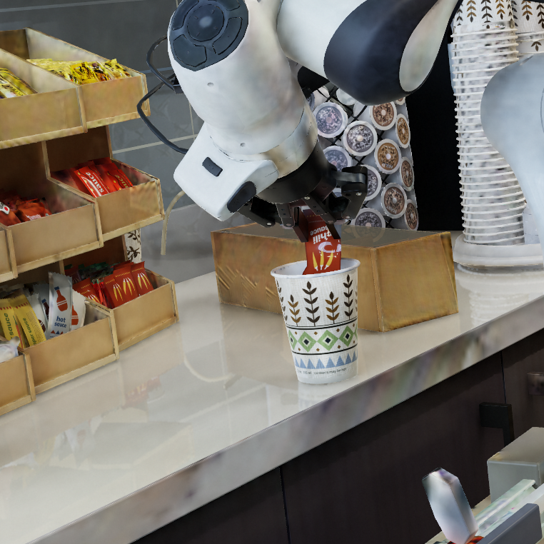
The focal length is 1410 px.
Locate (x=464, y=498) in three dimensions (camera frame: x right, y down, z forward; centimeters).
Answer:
(15.9, 18.7, 116.0)

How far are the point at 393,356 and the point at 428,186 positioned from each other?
2.705 feet

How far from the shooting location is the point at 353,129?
202.2 cm

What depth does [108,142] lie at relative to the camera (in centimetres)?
175.5

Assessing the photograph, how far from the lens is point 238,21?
107.9 cm

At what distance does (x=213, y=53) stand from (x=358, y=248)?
0.540 m

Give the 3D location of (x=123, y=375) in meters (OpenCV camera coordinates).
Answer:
(-0.160, 0.112, 1.523)

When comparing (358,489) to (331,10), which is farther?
(358,489)

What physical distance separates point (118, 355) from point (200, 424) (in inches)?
12.87

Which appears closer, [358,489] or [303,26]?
[303,26]

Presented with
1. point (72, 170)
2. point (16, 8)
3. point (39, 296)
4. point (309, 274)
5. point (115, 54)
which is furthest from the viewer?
point (115, 54)

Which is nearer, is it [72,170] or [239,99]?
[239,99]

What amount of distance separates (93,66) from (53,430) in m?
0.518

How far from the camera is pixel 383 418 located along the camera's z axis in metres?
1.437

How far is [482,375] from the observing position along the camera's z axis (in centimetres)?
159.9

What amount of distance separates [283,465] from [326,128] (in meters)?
0.819

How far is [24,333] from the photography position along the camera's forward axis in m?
1.521

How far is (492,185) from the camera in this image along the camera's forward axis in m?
1.875

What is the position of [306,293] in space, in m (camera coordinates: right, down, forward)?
(0.033, 0.021, 1.360)

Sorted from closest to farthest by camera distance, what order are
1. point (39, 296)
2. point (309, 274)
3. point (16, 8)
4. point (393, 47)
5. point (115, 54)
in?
point (393, 47), point (309, 274), point (39, 296), point (16, 8), point (115, 54)

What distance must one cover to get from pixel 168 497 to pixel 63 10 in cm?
93.3

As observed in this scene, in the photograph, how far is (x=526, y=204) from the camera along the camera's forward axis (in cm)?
189.4

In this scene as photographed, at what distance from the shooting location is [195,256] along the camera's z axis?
208.9 cm
